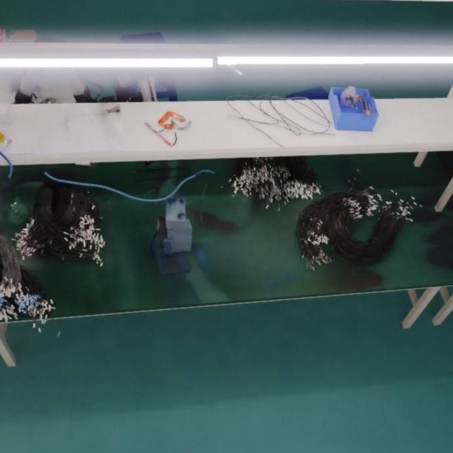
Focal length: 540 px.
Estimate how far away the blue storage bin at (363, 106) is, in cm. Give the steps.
Real span: about 20.6 cm
Opposite edges: (330, 108), (377, 110)
Span in the image = sqrt((377 - 330)^2 + (110 - 108)^2) = 47 px
Distance = focal length * real span / span in the image = 540 * 20.6 / 47 = 236.7 cm
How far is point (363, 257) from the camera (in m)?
2.441
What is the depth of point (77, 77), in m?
2.322
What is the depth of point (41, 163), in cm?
206.1
